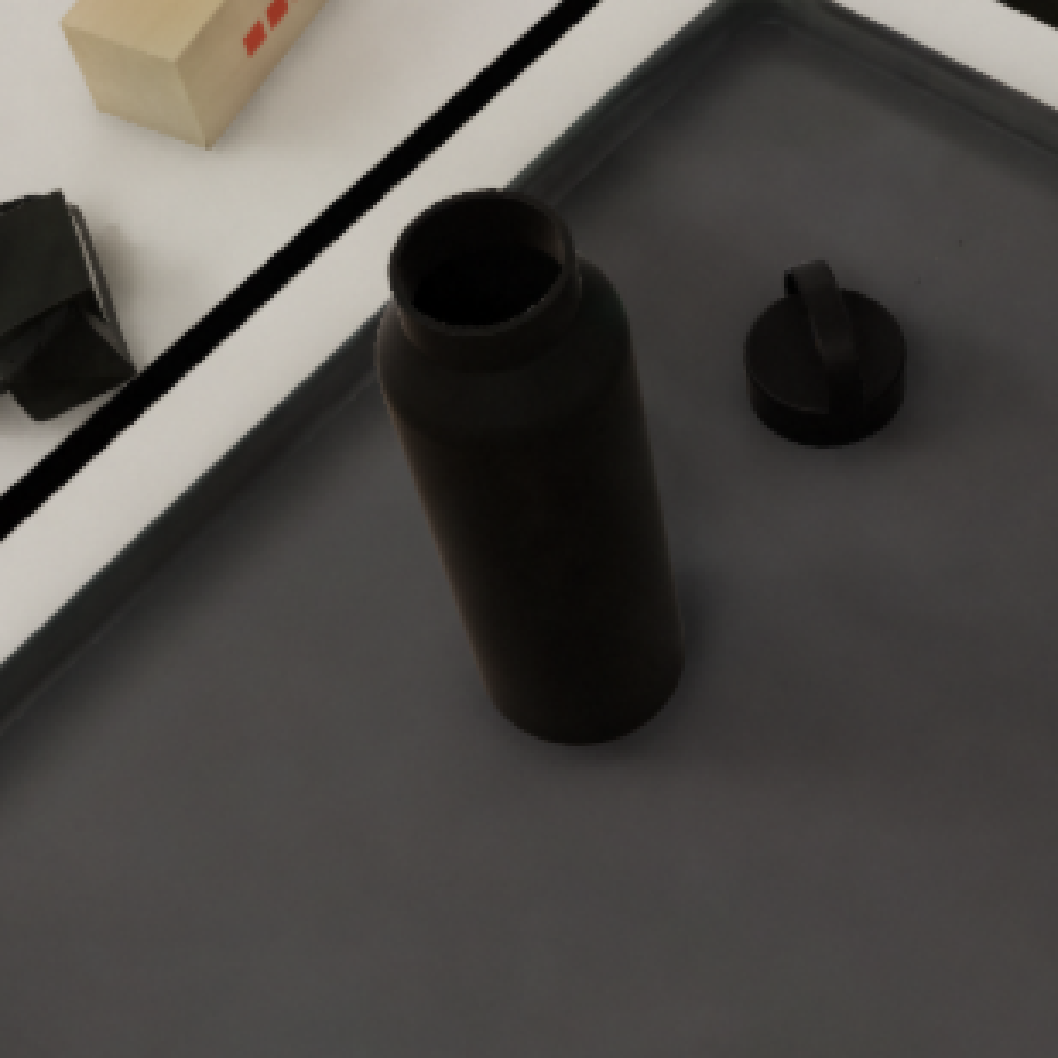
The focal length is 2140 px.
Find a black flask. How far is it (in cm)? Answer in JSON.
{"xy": [505, 333], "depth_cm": 57.7}
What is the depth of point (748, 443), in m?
0.81
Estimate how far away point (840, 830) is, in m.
0.71
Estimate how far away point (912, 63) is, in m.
0.89
